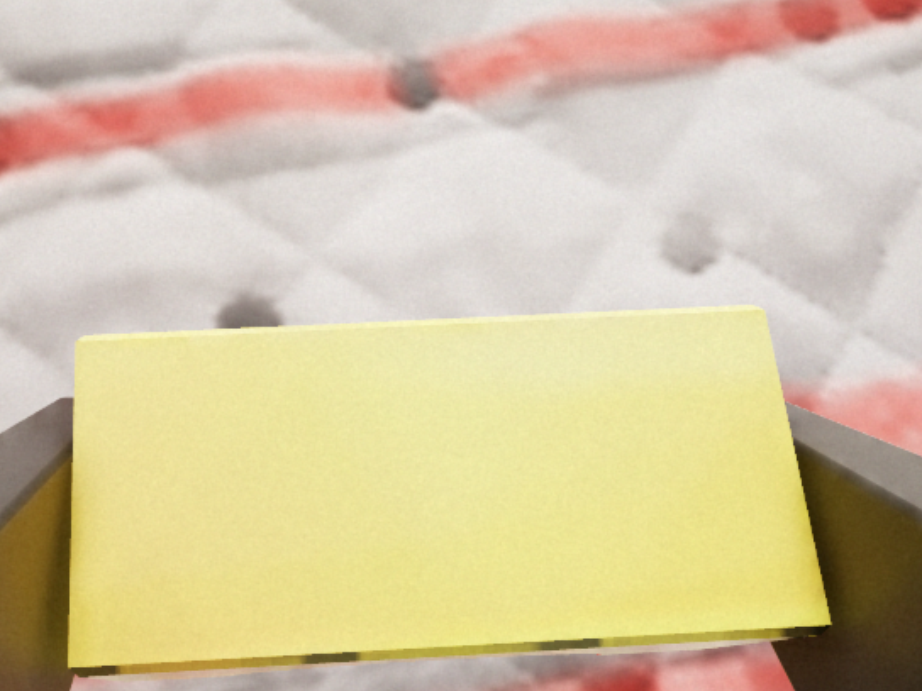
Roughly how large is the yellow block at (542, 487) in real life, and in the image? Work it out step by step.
True span ≈ 5.9 cm
Endpoints: (71, 510), (799, 476)
Apparent span = sqrt((799 - 71)^2 + (510 - 476)^2) = 729 px
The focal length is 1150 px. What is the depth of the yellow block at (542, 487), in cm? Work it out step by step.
Distance = focal length * true span / apparent span = 1150 * 5.9 / 729 = 9.3 cm
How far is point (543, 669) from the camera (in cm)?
14.5
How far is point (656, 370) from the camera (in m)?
0.096
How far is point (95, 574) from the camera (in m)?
0.090
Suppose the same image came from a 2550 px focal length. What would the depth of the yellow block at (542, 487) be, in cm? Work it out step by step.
Distance = focal length * true span / apparent span = 2550 * 5.9 / 729 = 20.6 cm
